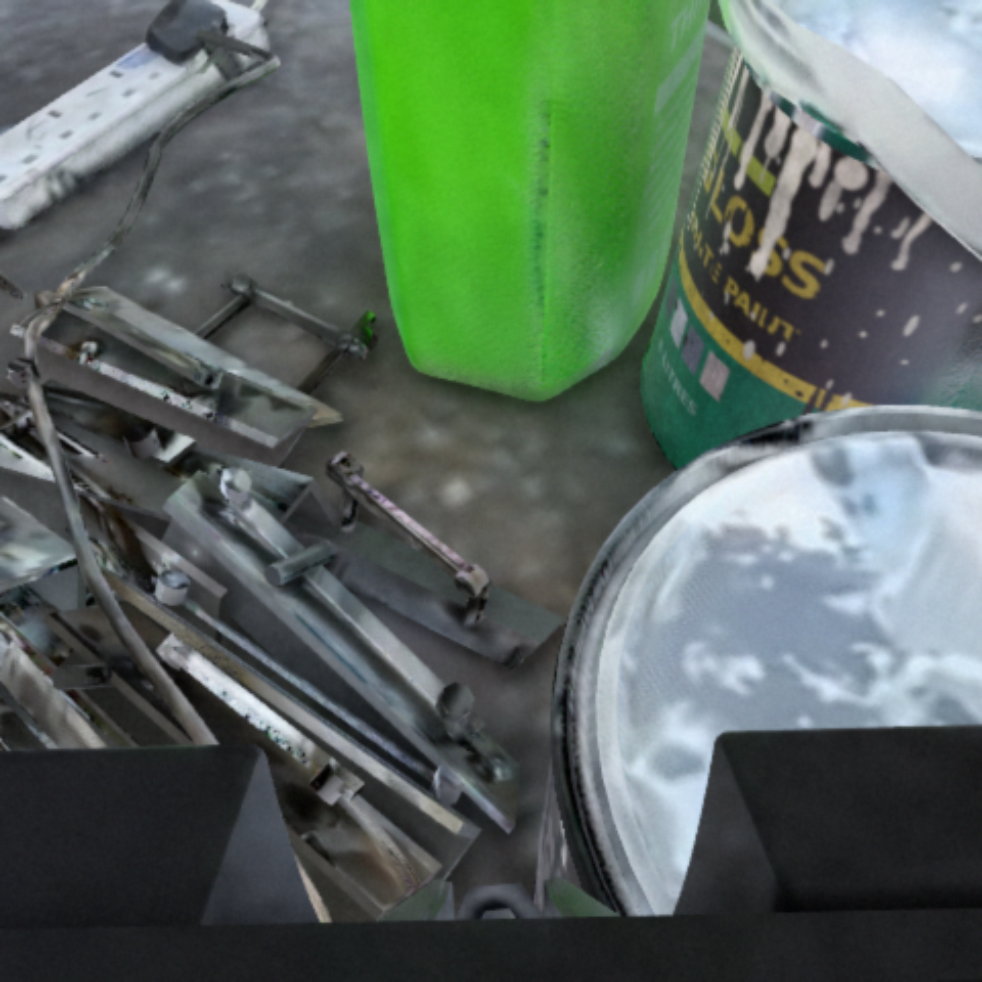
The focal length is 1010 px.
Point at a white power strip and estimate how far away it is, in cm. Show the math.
Position in the image: (86, 117)
Endpoints: (79, 85), (124, 155)
Span in the image = √((124 - 79)² + (155 - 85)²) = 83 px
True span ≈ 5.1 cm
Distance from the camera = focal length × true span / span in the image = 1010 × 5.1 / 83 = 62.1 cm
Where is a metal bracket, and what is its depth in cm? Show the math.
Position in the image: (397, 802)
Endpoints: (161, 574), (466, 850)
Span in the image = √((466 - 161)² + (850 - 574)²) = 411 px
True span ≈ 14.8 cm
Distance from the camera = focal length × true span / span in the image = 1010 × 14.8 / 411 = 36.4 cm
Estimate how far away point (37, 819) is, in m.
0.045
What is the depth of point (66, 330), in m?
0.483
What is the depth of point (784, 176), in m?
0.326
